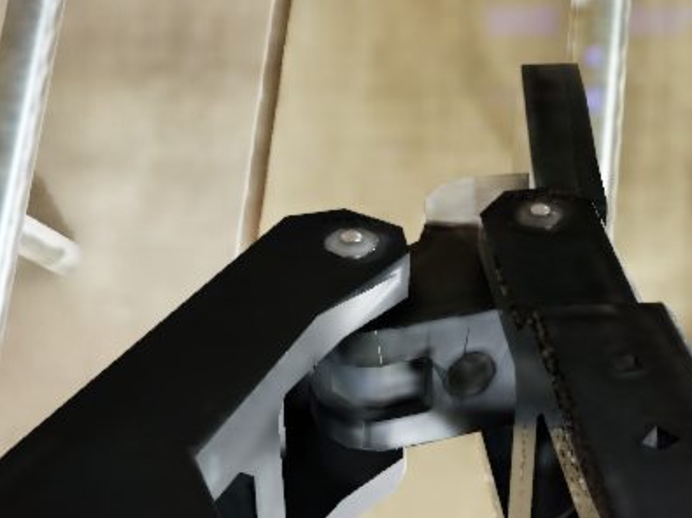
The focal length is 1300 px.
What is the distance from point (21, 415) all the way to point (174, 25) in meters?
0.10

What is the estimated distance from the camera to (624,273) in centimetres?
11.5

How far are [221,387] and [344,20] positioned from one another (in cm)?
21.7

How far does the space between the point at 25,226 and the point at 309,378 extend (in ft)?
0.55

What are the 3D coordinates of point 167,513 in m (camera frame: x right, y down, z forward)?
(-0.012, 0.018, 0.091)

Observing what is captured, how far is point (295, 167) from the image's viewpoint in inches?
11.94

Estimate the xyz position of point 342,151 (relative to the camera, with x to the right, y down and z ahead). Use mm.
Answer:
(-1, -25, 301)

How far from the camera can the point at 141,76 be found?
0.32m

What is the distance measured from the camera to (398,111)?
0.30 m

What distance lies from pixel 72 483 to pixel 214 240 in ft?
0.69

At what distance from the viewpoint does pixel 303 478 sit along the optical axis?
0.13 m

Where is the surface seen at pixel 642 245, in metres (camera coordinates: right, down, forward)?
(0.063, -0.003, 0.276)

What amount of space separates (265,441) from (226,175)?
0.20 meters

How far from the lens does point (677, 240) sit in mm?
275

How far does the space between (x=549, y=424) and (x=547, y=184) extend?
42 millimetres

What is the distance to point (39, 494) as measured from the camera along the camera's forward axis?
0.09 meters

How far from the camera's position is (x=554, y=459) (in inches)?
4.15

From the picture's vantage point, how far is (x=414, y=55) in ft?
0.99
